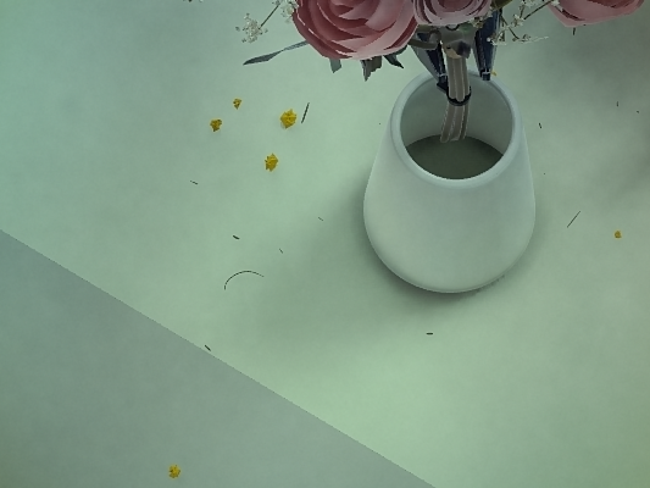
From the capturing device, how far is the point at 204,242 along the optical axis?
886 millimetres

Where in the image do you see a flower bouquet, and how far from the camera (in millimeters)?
(451,21), 502 millimeters

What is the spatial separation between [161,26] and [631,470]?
318 millimetres

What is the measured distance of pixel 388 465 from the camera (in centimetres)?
85.6

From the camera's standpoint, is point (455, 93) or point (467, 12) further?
point (455, 93)

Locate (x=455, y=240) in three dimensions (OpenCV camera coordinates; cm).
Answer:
(5.8, -0.1, 80.1)

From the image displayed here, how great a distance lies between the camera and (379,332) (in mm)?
871

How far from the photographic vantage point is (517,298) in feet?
2.862

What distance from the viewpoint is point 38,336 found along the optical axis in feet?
2.882

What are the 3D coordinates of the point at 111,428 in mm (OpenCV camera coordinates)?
(-102, 88, 866)

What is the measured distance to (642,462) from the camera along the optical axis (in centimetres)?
85.1

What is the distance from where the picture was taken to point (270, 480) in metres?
0.857

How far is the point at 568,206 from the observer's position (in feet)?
2.894

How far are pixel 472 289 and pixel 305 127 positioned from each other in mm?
116

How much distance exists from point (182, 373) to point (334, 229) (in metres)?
0.102

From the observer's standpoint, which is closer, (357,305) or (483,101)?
(483,101)

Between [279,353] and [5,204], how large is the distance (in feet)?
0.510

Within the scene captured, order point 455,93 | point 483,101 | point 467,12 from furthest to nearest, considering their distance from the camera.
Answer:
point 483,101 > point 455,93 > point 467,12
